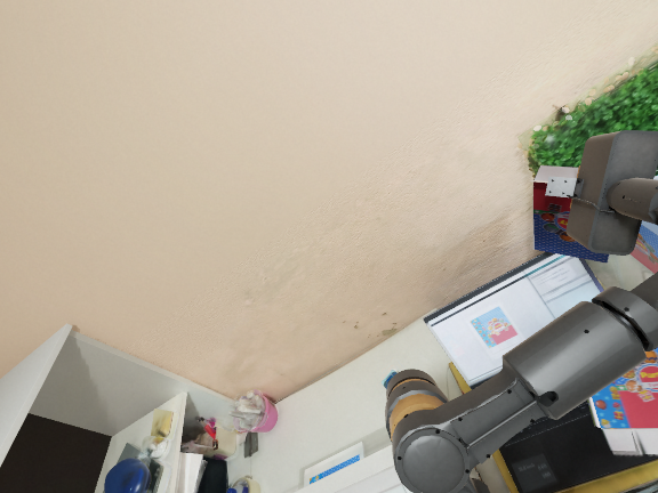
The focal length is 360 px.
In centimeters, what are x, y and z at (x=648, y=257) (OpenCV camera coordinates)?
(70.9, 2.4, 78.8)

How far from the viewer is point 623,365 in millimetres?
278

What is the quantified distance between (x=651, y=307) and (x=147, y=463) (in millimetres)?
1179

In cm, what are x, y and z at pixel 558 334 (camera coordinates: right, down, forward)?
(19.1, 7.4, 29.7)

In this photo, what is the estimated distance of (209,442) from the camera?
4.229 feet

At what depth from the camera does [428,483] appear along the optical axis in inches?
11.89

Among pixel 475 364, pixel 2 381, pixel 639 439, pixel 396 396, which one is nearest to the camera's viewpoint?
pixel 396 396

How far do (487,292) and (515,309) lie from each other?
7.4 centimetres

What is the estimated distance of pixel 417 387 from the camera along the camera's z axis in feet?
1.243

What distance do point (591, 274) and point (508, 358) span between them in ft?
1.981

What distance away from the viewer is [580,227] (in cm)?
46.3

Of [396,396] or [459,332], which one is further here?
[459,332]

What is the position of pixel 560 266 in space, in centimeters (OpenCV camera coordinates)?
(49.9, 4.3, 76.7)

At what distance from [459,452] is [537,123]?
0.719 meters

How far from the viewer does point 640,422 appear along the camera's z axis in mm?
659

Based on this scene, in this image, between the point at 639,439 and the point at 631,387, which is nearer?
the point at 639,439

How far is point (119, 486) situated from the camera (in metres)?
0.925

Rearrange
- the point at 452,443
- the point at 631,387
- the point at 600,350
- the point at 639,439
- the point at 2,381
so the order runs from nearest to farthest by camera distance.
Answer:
the point at 600,350 → the point at 452,443 → the point at 639,439 → the point at 631,387 → the point at 2,381

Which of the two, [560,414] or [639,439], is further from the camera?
[639,439]

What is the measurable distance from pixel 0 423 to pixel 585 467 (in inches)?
46.98

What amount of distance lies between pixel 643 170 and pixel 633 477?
587 millimetres

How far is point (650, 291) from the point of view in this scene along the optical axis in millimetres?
299

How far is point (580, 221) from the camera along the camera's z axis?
0.466m
